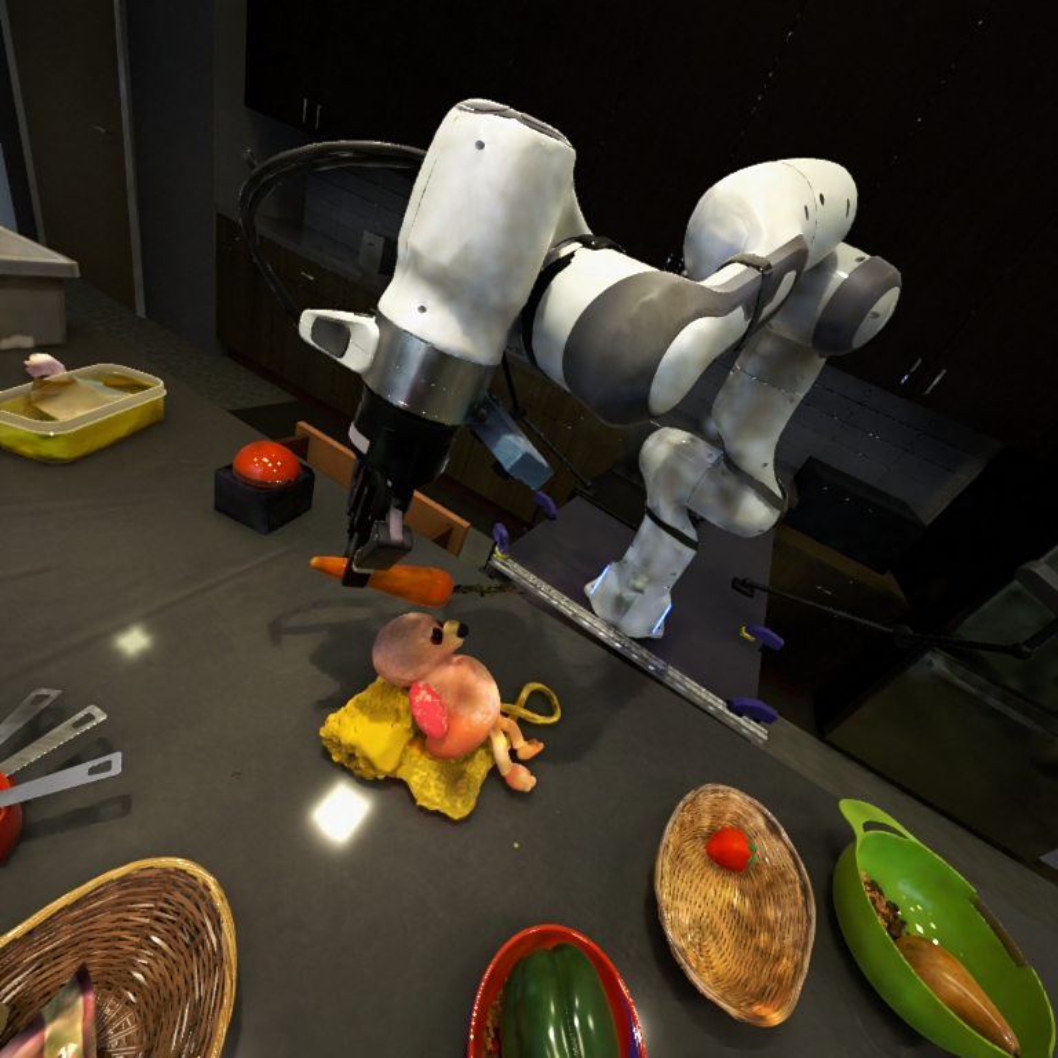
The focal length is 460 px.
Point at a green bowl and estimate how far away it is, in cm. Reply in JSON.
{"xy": [971, 940], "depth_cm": 52.4}
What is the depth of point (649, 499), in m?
0.848
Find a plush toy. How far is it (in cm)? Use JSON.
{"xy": [469, 712], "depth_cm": 49.4}
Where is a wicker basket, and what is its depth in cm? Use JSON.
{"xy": [704, 974], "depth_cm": 44.4}
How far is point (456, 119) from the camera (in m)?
0.247
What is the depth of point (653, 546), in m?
0.848
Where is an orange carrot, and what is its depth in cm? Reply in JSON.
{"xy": [436, 590], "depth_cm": 45.0}
